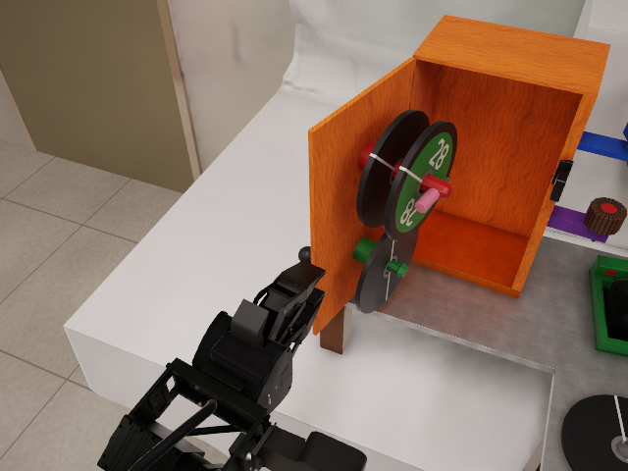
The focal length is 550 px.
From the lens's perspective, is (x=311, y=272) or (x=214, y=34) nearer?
(x=311, y=272)

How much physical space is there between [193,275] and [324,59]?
2.505 feet

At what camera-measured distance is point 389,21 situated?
136.4 centimetres

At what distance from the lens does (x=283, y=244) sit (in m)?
1.096

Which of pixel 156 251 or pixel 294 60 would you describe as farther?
pixel 294 60

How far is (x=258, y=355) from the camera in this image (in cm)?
46.3

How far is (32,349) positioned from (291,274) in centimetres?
170.1

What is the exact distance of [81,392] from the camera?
1.781 m

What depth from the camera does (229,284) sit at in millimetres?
1025

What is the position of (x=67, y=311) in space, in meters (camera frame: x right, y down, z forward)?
(-0.903, 0.278, 2.016)

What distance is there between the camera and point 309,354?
913 millimetres

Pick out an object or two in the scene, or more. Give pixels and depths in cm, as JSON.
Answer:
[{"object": "locking pin", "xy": [431, 194], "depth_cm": 57.6}, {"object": "disc", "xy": [442, 139], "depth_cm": 58.3}, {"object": "brown cylinder", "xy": [599, 214], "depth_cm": 64.9}]

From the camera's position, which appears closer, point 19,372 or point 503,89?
point 503,89

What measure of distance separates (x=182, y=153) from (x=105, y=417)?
3.578 feet

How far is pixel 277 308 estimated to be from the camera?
51.2 cm

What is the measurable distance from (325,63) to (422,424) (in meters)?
1.023

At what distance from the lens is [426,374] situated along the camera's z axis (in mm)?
884

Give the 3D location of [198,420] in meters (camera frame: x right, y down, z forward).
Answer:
(-0.084, 0.135, 0.403)
